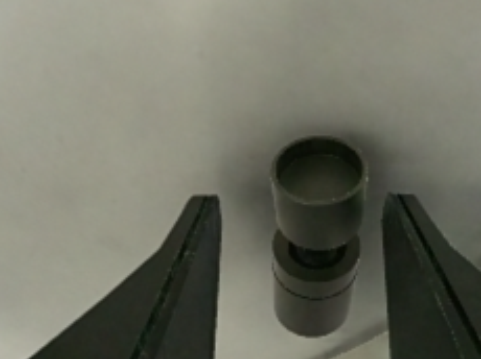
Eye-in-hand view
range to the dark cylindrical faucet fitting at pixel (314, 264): 0.115 m
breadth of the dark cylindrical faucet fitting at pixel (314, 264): 0.026 m
